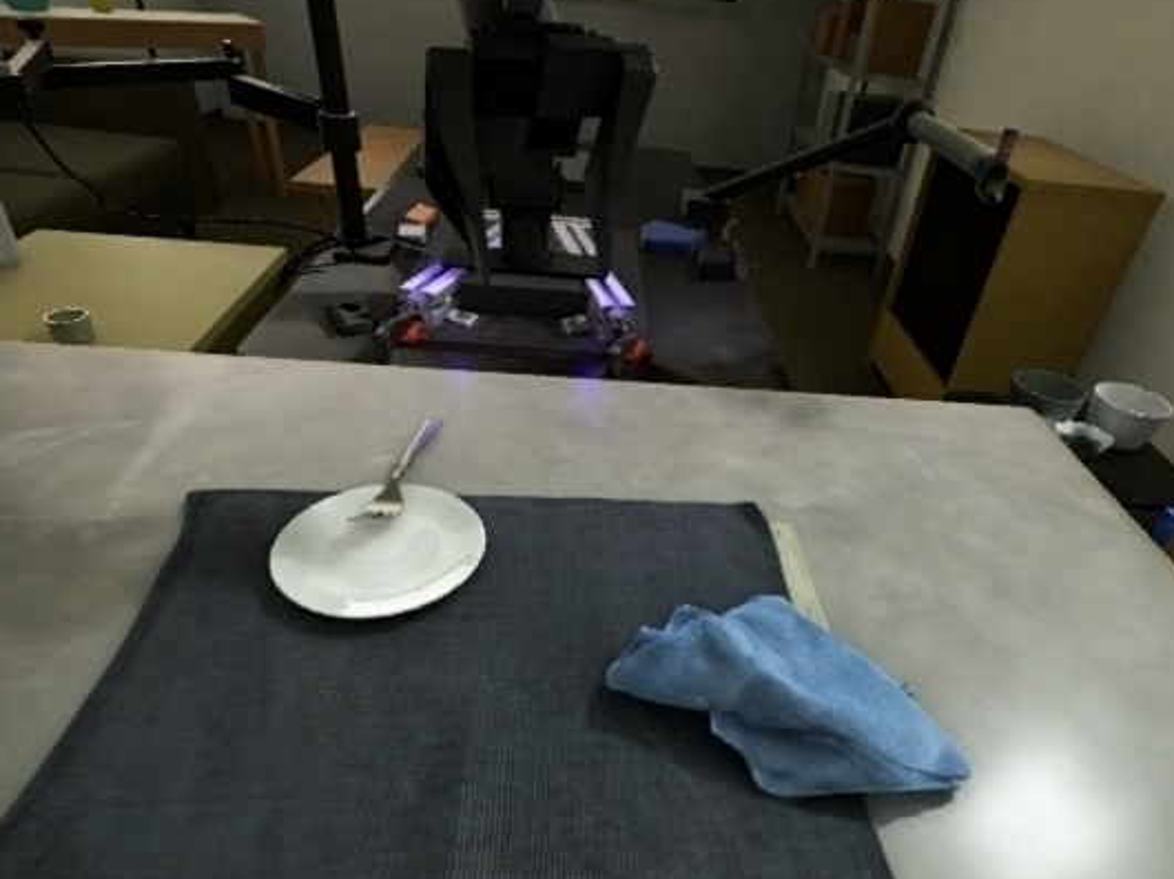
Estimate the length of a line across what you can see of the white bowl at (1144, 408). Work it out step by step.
Physical size ≈ 14.0 cm
Edge pixels: (1096, 387), (1153, 436)
Size in the image = √((1153 - 1096)² + (436 - 387)²) = 75 px
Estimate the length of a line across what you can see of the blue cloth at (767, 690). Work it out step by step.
Physical size ≈ 17.8 cm
Edge pixels: (666, 623), (919, 790)
Size in the image = √((919 - 666)² + (790 - 623)²) = 303 px
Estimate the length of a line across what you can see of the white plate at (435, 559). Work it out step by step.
Physical size ≈ 13.8 cm
Edge pixels: (270, 551), (482, 551)
Size in the image = 482 - 270 = 212 px
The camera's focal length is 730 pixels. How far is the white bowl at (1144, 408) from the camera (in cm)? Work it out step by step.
Depth = focal length · physical size / size in the image = 730 · 14.0 / 75 = 136.3 cm
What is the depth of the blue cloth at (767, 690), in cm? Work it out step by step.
Depth = focal length · physical size / size in the image = 730 · 17.8 / 303 = 42.9 cm
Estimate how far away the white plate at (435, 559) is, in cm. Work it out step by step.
Depth = focal length · physical size / size in the image = 730 · 13.8 / 212 = 47.5 cm
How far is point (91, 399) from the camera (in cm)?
63.3
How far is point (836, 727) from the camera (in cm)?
39.0
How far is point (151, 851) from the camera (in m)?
0.339
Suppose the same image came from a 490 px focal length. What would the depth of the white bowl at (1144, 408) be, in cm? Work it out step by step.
Depth = focal length · physical size / size in the image = 490 · 14.0 / 75 = 91.5 cm
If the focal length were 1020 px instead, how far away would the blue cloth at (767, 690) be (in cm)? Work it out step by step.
Depth = focal length · physical size / size in the image = 1020 · 17.8 / 303 = 59.9 cm
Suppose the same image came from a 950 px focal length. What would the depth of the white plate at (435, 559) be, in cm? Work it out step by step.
Depth = focal length · physical size / size in the image = 950 · 13.8 / 212 = 61.8 cm
